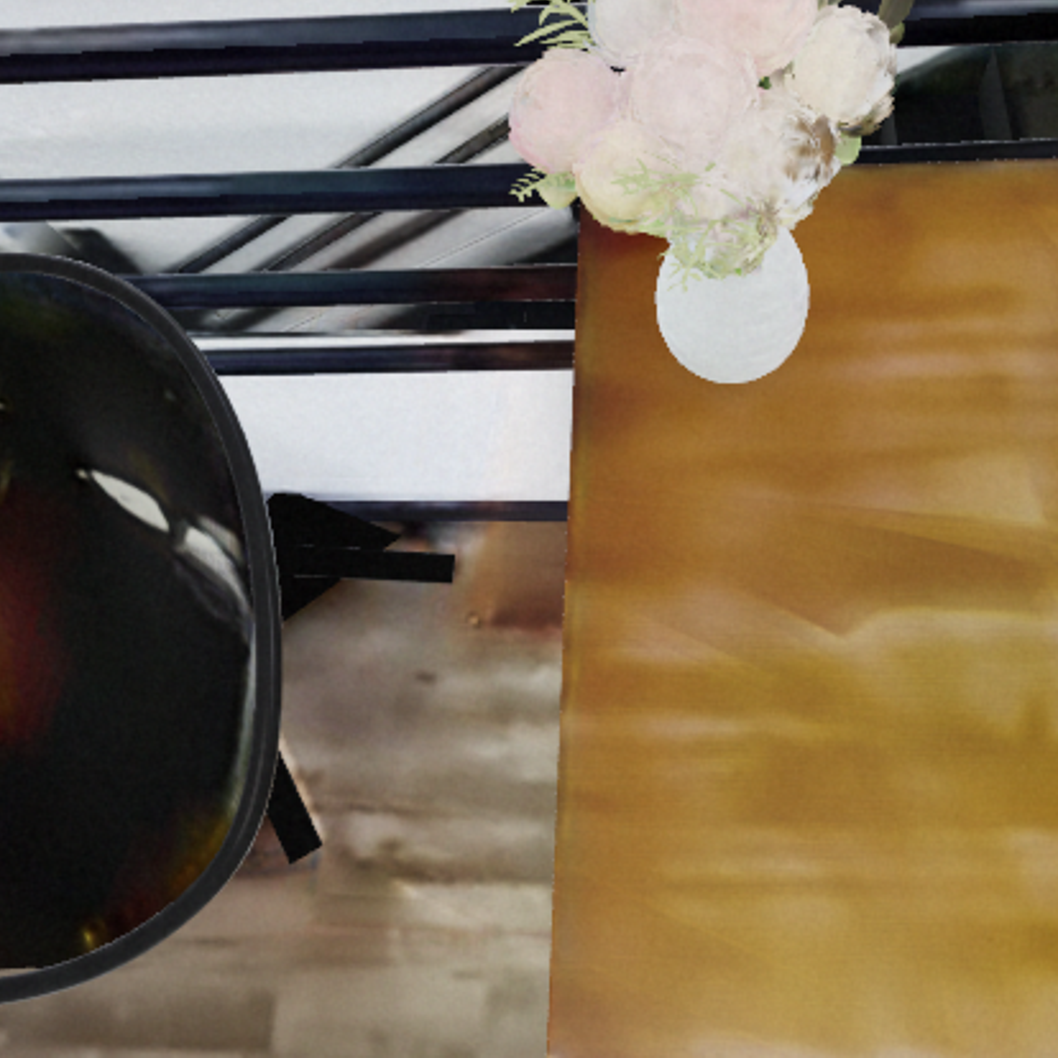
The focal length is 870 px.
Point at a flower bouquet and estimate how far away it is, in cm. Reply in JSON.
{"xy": [701, 103], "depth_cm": 34.8}
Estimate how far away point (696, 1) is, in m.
0.353
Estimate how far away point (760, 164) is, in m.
0.352
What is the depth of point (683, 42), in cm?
35.4
